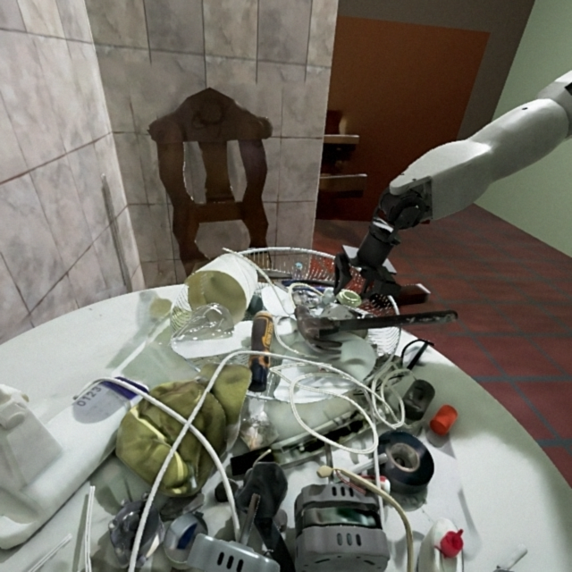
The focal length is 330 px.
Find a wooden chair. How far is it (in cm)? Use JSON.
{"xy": [214, 113], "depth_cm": 121.3}
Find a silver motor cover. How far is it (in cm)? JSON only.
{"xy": [203, 552], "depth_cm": 28.6}
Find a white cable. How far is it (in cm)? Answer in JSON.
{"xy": [159, 478], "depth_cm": 36.0}
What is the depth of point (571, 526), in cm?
39.9
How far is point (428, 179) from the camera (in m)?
0.547
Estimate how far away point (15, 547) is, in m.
0.342
